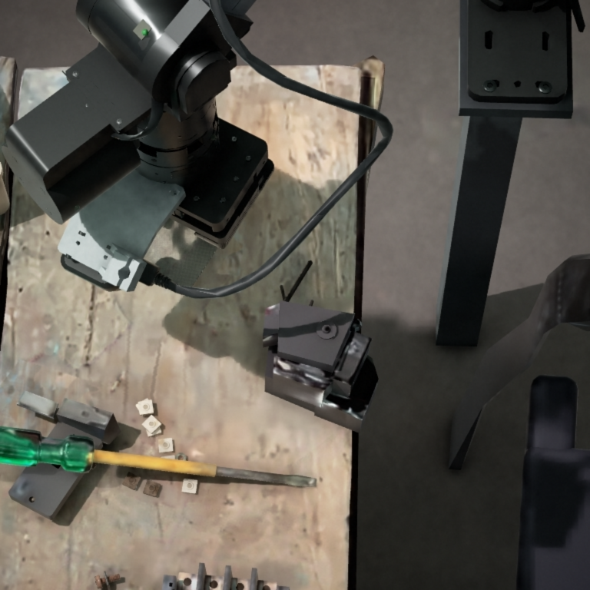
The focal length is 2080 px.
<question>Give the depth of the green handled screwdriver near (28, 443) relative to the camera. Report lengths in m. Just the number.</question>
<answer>1.33</answer>
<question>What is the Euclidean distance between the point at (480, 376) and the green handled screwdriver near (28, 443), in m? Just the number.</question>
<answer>0.70</answer>
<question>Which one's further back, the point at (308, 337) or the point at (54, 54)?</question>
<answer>point at (54, 54)</answer>
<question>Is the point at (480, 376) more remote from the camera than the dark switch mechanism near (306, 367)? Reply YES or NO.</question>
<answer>YES</answer>
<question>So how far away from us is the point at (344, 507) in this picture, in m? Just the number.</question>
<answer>1.36</answer>
